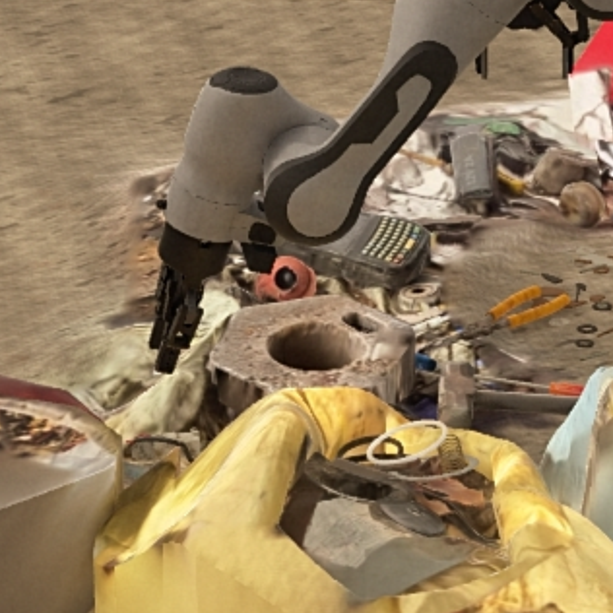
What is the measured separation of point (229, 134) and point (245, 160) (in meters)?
0.035

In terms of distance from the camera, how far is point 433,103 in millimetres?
4275

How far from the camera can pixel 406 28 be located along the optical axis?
4.277 metres

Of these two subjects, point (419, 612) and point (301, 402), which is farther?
point (301, 402)

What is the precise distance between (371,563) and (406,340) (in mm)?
902

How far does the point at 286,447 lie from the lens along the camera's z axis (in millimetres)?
3922

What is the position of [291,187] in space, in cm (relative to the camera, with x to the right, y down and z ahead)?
(-1.5, -12.3, 427.9)

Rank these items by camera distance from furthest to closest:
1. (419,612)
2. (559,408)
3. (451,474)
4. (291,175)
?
(559,408), (291,175), (451,474), (419,612)

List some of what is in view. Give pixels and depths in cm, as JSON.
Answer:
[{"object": "grey-brown container", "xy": [22, 582], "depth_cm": 397.9}, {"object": "grey rectangular block", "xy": [468, 146], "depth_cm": 515.5}]

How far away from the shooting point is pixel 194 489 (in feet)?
13.218

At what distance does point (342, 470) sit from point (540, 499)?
0.728ft

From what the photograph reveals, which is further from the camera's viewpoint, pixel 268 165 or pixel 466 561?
pixel 268 165

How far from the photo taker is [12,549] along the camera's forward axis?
3958 mm

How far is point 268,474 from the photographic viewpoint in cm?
389.6

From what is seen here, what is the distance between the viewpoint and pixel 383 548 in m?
3.811

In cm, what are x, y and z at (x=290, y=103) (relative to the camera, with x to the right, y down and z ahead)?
(-1.7, -21.3, 435.4)

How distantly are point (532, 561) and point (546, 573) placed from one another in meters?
0.023

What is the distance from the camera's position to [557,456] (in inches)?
157.97
